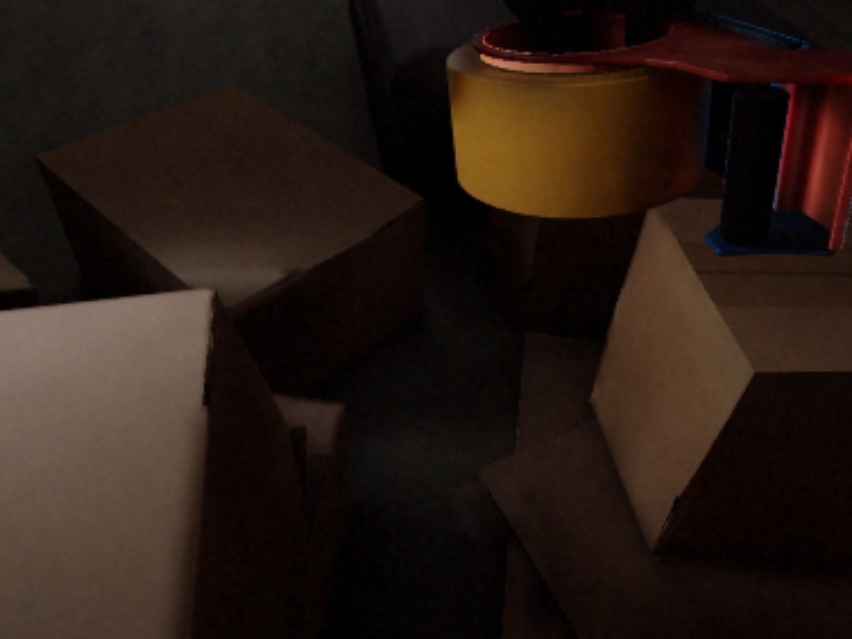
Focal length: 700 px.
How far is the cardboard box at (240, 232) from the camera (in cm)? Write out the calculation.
True size ≈ 30.8 cm
Edge pixels: (84, 138), (400, 328)
Size in the image = √((400 - 84)² + (328 - 138)²) = 369 px
Depth = focal length · true size / size in the image = 700 · 30.8 / 369 = 58.4 cm
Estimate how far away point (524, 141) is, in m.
0.251
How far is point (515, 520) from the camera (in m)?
0.458
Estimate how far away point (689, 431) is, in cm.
38.2
